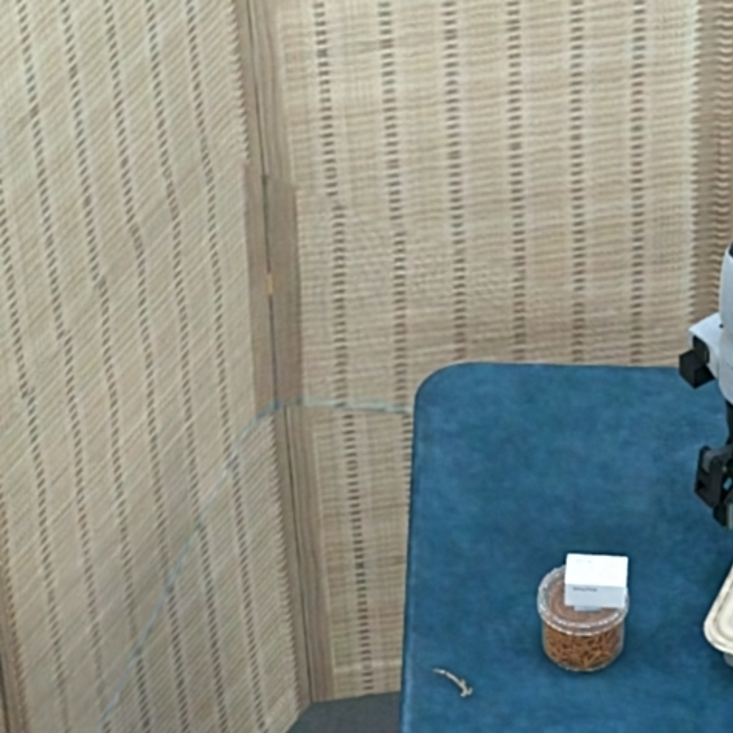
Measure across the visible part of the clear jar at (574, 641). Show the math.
Real span ≈ 7.6 cm
Edge pixels: (542, 640), (622, 643)
Apparent span = √((622 - 542)² + (643 - 640)²) = 80 px
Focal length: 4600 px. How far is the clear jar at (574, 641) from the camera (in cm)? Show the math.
Depth = focal length × real span / apparent span = 4600 × 7.6 / 80 = 437.0 cm
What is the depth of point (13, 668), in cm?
461.5
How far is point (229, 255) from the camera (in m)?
4.727
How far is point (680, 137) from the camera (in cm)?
481.9
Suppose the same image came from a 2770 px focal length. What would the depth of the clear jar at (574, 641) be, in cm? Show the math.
Depth = focal length × real span / apparent span = 2770 × 7.6 / 80 = 263.1 cm
